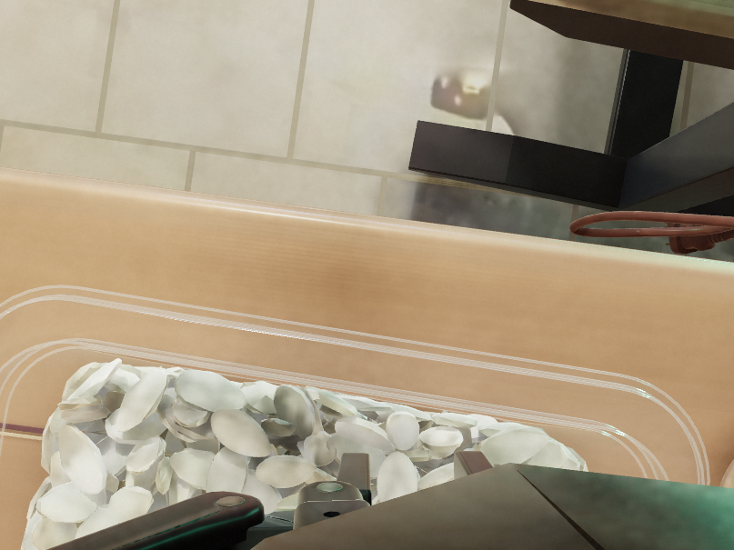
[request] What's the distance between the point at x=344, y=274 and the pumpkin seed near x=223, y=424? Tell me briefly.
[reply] Around 7.0cm, point to point.
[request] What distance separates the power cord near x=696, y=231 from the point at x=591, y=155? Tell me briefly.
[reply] About 54.7cm apart.
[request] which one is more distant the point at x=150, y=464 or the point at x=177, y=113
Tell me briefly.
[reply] The point at x=177, y=113 is deeper.
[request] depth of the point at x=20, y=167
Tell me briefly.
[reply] 110.2cm, roughly.
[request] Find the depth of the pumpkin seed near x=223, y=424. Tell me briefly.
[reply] Estimated at 17.8cm.
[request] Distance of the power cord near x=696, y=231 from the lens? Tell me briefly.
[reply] Roughly 43.8cm from the viewpoint.
